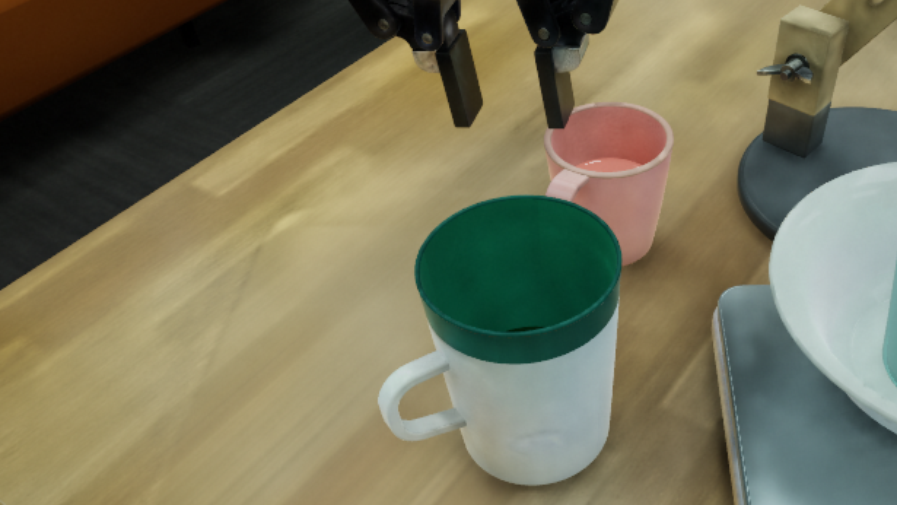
The z-distance from the camera to the white cup seen at (501, 261) is 14 inches.
Tip to tip, the white cup seen at (501, 261) measures about 4 inches.
Width-wise, the white cup seen at (501, 261) comes in at 3 inches.
